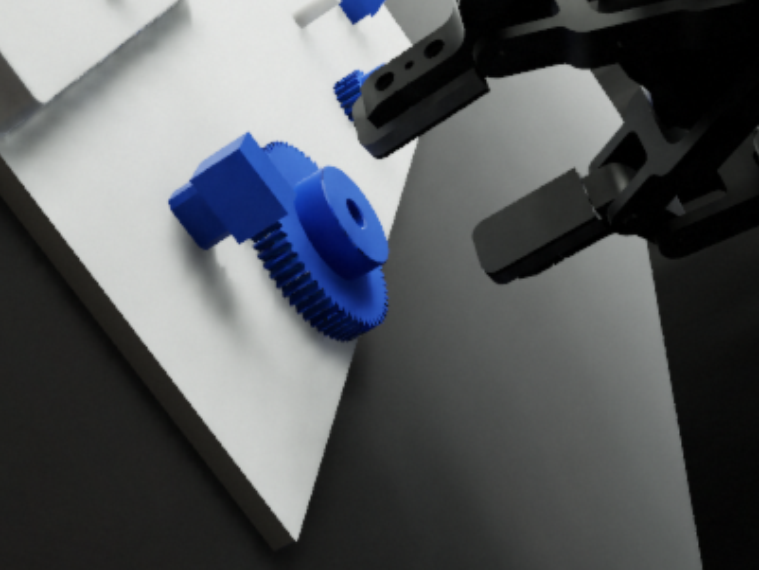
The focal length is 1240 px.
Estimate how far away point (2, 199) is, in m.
0.268
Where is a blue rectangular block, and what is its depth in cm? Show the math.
Pixel: (220, 192)
Endpoints: (187, 231), (274, 165)
Apparent span = sqrt((274 - 187)**2 + (231 - 165)**2) = 109 px
True span ~ 2.8 cm
Distance = focal length * true span / apparent span = 1240 * 2.8 / 109 = 31.9 cm
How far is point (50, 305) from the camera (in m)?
0.261
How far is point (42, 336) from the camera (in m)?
0.253
